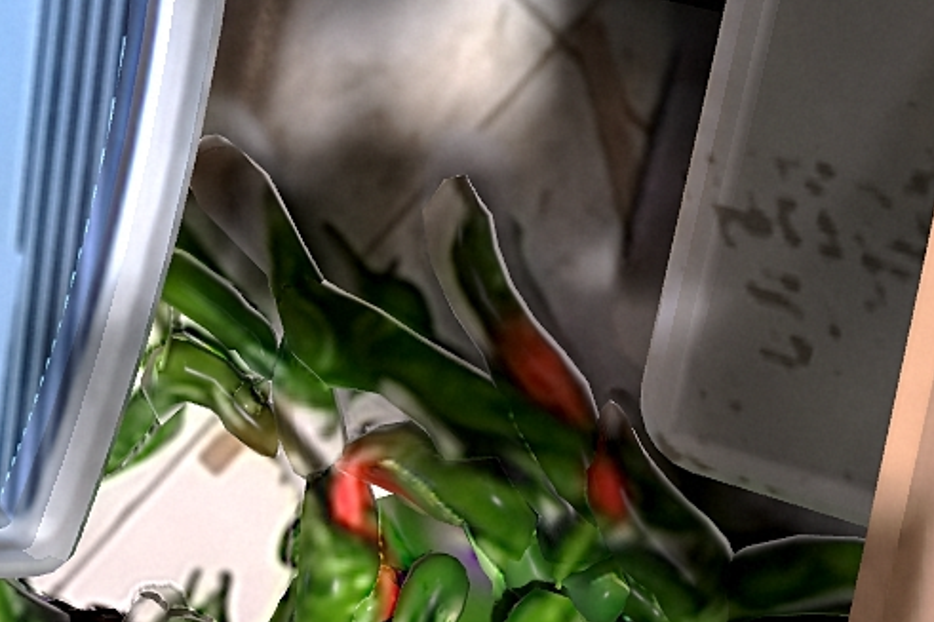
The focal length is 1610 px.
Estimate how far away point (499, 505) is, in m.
0.571
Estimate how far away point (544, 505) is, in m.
0.575
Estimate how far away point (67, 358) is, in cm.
27.4
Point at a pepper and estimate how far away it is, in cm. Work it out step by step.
Position in the image: (248, 221)
Edge pixels: (228, 236), (279, 196)
Size in the image = √((279 - 228)² + (236 - 196)²) = 65 px
True size ≈ 2.4 cm
Distance from the camera = focal length · true size / size in the image = 1610 · 2.4 / 65 = 59.4 cm
